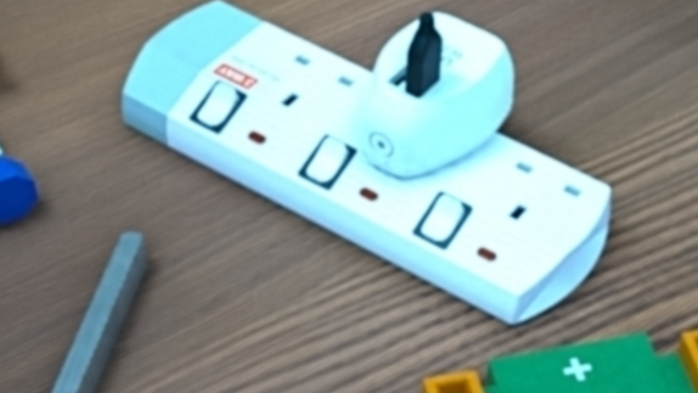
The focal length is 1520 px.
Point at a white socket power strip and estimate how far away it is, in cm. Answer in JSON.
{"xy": [505, 264], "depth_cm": 57.1}
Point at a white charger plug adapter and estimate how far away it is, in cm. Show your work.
Pixel: (457, 99)
Edges: (402, 176), (470, 25)
Size in pixels = sqrt((470 - 402)^2 + (176 - 25)^2) = 166 px
Physical size: about 6.8 cm
Depth = focal length * physical size / size in pixels = 1520 * 6.8 / 166 = 62.3 cm
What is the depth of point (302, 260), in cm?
59.1
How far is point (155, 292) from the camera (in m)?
0.573
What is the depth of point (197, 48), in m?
0.633
